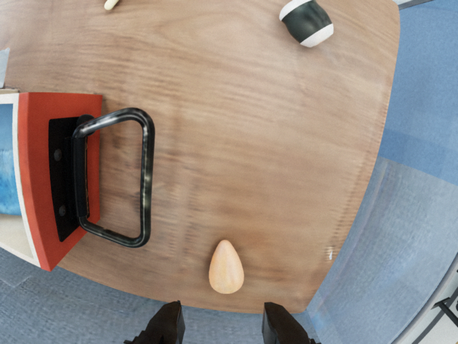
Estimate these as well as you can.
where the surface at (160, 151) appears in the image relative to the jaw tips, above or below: above
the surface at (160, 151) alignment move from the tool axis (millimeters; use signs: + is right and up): [-52, 111]
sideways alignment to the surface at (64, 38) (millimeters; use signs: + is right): -153
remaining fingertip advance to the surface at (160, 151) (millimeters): 47
